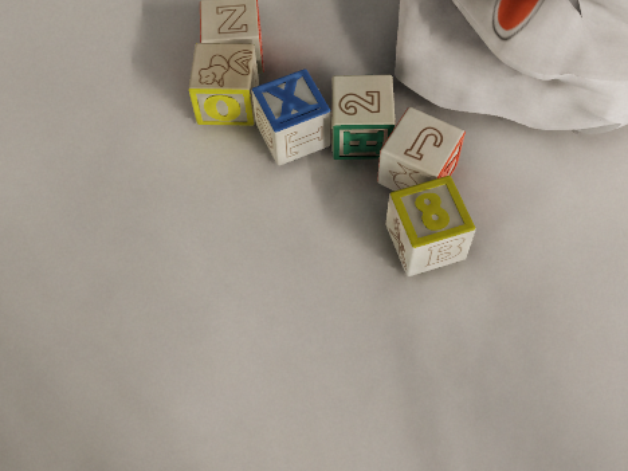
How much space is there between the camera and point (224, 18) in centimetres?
40.0

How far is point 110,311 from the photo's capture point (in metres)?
0.359

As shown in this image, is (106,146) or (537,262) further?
(106,146)

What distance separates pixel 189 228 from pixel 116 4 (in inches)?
6.17

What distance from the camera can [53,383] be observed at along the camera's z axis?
34.4 cm

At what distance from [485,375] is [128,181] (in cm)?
19.4

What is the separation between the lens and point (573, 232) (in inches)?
14.68

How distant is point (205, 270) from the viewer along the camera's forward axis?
36.7 centimetres

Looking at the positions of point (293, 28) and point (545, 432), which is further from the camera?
point (293, 28)

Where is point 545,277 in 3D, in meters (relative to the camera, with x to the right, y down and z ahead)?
(0.107, 0.019, 0.363)

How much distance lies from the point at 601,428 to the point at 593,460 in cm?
1.4

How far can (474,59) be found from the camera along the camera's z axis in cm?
38.9

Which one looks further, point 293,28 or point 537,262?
point 293,28

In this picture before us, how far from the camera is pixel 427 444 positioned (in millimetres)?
329

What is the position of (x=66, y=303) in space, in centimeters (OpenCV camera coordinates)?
(-11.3, 3.1, 36.1)

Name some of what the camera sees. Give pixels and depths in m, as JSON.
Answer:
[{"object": "white bag", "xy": [603, 31], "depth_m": 0.362}]

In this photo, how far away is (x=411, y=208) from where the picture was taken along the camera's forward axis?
1.136 ft

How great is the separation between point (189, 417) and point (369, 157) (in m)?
0.151
